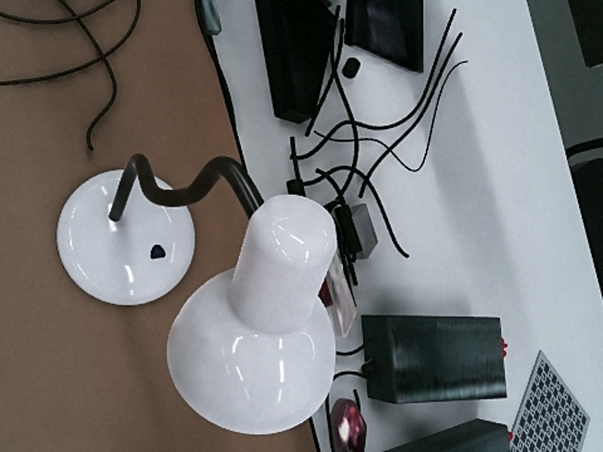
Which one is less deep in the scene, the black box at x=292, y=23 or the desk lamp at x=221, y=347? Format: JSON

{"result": "desk lamp"}

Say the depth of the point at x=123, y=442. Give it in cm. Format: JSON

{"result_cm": 50.5}

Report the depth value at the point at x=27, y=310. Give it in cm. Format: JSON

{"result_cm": 47.2}

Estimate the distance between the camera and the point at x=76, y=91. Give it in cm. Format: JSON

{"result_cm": 52.6}

